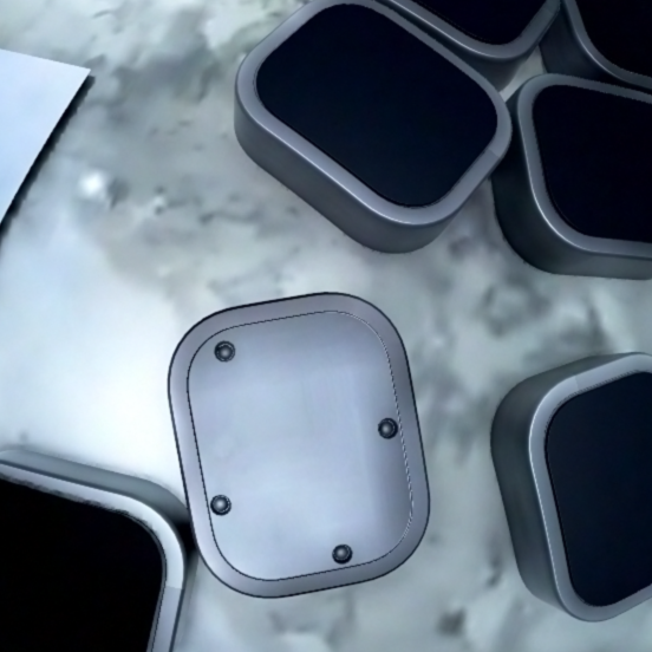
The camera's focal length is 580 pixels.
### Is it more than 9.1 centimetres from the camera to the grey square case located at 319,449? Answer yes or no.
yes

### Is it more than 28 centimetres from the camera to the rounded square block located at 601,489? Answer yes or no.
no

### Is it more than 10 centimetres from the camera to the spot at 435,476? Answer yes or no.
yes

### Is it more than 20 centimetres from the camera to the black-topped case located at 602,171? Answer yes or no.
no

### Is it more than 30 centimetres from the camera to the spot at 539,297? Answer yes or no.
no

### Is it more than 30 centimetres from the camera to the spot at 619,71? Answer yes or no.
no

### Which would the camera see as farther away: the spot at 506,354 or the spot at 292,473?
the spot at 506,354

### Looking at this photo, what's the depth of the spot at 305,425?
11.5 centimetres

